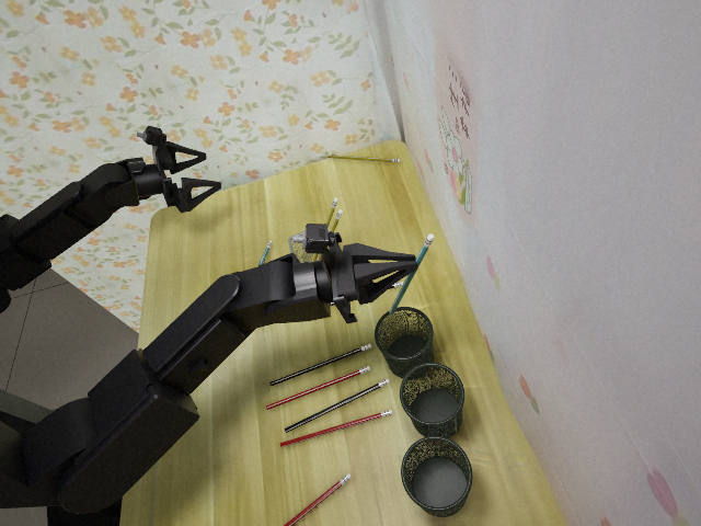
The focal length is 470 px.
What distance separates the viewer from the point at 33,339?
1.961 meters

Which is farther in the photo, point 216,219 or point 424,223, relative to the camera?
point 216,219

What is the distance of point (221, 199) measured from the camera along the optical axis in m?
1.088

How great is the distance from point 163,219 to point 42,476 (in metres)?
0.672

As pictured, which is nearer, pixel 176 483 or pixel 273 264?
pixel 273 264

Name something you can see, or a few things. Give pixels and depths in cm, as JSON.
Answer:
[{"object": "round mesh holder", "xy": [448, 414], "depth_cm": 71.2}, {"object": "black pencil", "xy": [386, 382], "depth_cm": 75.5}, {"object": "red pencil", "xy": [306, 510], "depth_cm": 67.6}]

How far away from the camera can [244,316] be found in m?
0.599

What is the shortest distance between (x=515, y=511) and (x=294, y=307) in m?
0.403

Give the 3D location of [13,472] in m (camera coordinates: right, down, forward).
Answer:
(-0.362, 0.225, 0.505)

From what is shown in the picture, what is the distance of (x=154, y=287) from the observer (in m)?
0.983

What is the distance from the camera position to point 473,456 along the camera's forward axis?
26.53 inches

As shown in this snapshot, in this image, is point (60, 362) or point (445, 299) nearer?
point (445, 299)

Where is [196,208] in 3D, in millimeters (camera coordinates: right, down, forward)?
(-357, -126, 1090)

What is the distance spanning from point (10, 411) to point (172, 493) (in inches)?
14.36

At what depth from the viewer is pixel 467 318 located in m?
0.794

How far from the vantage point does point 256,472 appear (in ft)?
2.385

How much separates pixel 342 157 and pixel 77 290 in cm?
158.2

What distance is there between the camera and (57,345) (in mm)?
1913
